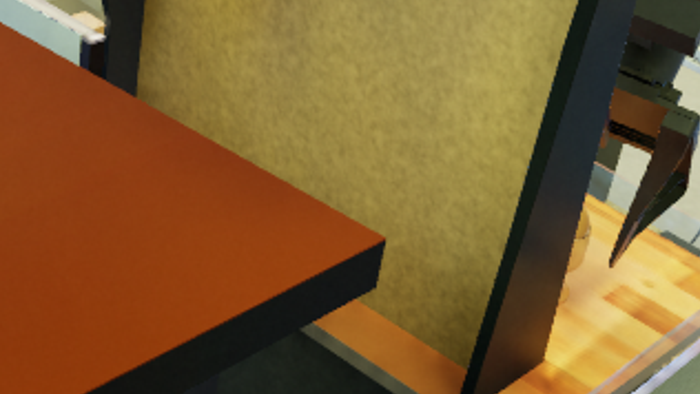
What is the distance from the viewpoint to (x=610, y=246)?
1119mm

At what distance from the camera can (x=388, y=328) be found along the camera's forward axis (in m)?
0.99

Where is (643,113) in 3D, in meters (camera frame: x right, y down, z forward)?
(0.190, -0.054, 0.992)

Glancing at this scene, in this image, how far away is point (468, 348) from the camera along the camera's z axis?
962 mm

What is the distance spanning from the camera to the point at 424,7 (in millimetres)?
898

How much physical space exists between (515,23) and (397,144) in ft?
0.41

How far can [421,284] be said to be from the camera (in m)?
0.97

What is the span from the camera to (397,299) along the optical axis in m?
0.99

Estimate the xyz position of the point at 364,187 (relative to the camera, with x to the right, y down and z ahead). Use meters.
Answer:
(0.009, -0.006, 0.976)

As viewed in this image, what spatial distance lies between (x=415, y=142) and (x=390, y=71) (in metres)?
0.04

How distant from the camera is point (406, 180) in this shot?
0.95m

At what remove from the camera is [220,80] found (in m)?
1.03

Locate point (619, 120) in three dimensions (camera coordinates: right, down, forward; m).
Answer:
(0.178, -0.051, 1.020)

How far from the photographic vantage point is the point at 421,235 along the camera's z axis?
95.7cm
